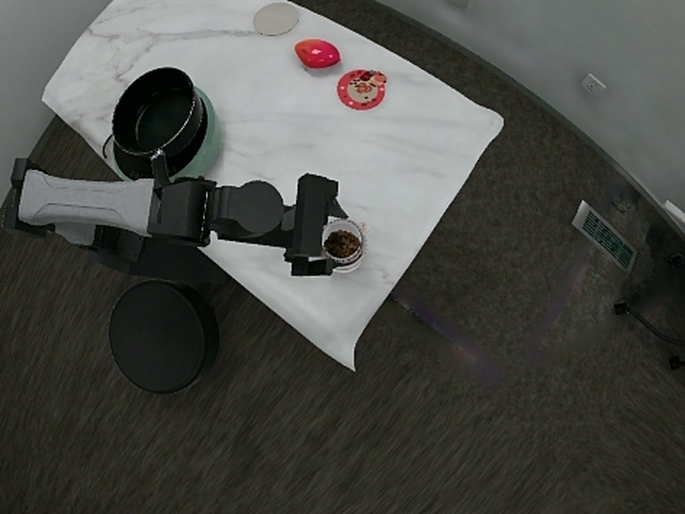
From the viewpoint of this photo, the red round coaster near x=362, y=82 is eighty centimetres away.
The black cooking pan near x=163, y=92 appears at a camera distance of seventy-three centimetres.
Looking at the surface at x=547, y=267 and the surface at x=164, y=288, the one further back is the surface at x=547, y=267.
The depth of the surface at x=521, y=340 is one hundred forty-four centimetres.
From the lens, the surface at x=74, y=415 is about one hundred forty-three centimetres away.
